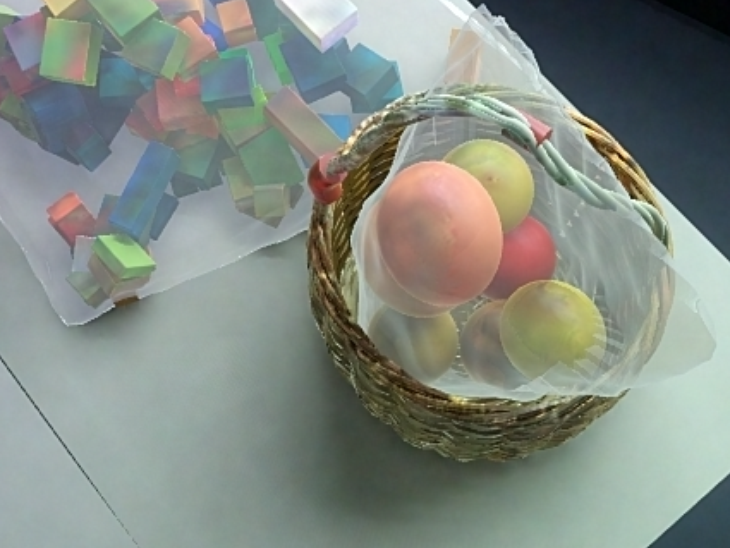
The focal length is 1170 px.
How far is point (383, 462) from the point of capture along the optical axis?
72.5 centimetres

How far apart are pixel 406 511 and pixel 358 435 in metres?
0.06

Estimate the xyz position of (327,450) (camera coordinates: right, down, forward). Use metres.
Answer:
(-0.023, 0.110, 0.731)

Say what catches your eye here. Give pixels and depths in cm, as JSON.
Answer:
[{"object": "tan wicker basket", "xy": [536, 423], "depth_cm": 62.0}]

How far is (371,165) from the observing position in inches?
28.56

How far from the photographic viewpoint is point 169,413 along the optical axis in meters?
0.75

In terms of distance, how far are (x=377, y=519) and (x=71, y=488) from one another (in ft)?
0.63

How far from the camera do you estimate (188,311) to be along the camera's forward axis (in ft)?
2.53

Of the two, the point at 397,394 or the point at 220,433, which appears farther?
the point at 220,433

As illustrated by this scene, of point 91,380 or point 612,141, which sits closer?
point 612,141

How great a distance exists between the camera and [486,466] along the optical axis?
71.7 centimetres

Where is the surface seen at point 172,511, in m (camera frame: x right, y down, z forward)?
(-0.118, 0.146, 0.728)

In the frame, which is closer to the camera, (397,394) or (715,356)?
(397,394)

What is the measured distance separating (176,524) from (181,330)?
0.12 m

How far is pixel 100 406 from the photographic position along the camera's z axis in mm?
755

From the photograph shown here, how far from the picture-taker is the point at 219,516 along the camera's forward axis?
724 mm

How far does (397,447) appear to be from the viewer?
0.73 meters

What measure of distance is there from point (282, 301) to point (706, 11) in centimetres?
109.6
